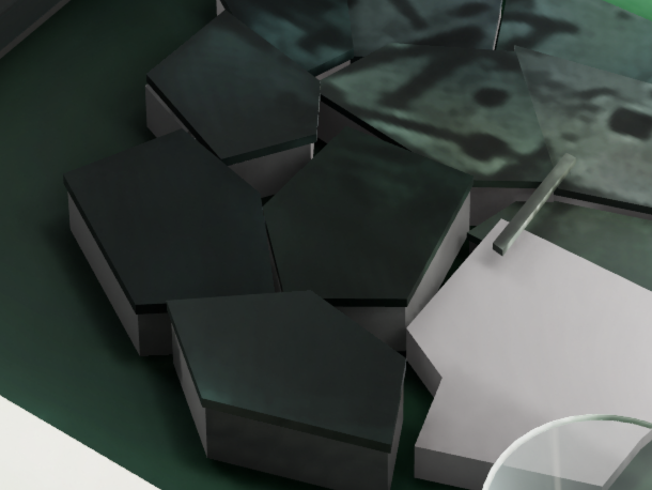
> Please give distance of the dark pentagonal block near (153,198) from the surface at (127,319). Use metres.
Approximately 0.035 m.
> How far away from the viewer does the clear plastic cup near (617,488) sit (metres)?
Approximately 1.082 m.
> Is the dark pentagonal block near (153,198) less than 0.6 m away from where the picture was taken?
No.
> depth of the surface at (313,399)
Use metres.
Approximately 1.116 m.
